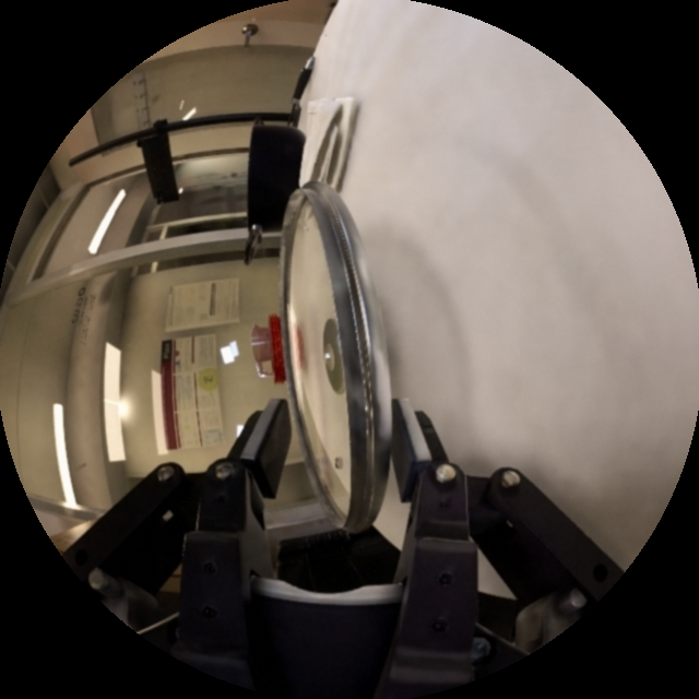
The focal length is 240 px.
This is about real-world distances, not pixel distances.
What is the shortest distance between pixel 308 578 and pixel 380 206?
1.891 ft

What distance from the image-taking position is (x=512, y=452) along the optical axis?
76 millimetres

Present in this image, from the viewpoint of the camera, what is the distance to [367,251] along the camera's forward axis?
7.13 inches

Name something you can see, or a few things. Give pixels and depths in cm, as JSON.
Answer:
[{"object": "white folded towel", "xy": [341, 111], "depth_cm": 15.8}, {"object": "glass pot lid", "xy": [336, 409], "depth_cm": 18.0}]

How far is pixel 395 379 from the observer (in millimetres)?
164

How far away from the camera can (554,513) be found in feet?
0.114

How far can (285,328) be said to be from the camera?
0.287 meters

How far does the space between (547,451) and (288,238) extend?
0.799 feet

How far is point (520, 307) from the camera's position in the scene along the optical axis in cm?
7.1

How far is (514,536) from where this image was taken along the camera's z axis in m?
0.038

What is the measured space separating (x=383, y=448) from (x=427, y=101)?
0.557 ft

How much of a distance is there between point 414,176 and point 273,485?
0.529 feet

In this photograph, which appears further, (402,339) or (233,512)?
(402,339)

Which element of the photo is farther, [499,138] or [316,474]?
[316,474]

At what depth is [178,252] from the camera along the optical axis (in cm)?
81.5

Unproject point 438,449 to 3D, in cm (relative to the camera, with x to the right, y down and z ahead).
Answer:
(2.9, 3.2, 7.0)

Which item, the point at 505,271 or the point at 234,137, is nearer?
the point at 505,271

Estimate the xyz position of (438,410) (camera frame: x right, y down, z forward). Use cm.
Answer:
(4.8, 3.2, 12.2)
